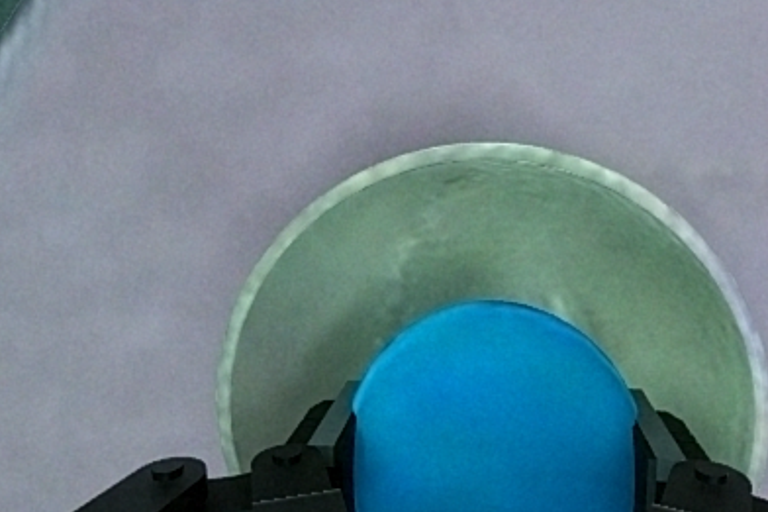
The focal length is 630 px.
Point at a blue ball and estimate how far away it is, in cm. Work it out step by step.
Location: (486, 438)
Edges: (354, 442), (632, 442)
Size in pixels = 632 - 354 = 278 px
Actual size: about 5.2 cm
Distance = focal length * actual size / size in pixels = 630 * 5.2 / 278 = 11.8 cm
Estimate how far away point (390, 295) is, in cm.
17.5
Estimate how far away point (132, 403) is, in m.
0.20
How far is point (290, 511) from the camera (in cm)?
8.4
